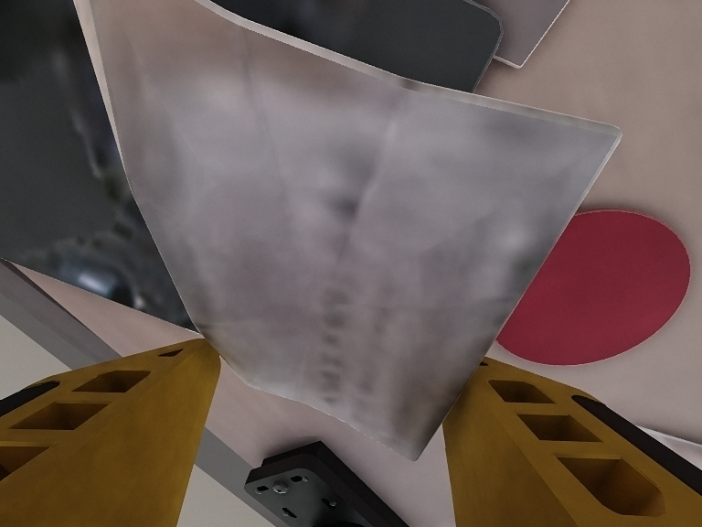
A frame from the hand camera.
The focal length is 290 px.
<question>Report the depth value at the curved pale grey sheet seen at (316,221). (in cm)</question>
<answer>Estimated at 5.9 cm.</answer>
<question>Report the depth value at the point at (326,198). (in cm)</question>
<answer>The point at (326,198) sits about 5.6 cm away.</answer>
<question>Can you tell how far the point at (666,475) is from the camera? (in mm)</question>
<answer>42 mm from the camera.</answer>
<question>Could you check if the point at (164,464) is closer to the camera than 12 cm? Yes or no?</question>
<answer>yes</answer>
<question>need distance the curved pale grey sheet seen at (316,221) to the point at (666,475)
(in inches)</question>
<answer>Looks like 2.7 in.</answer>
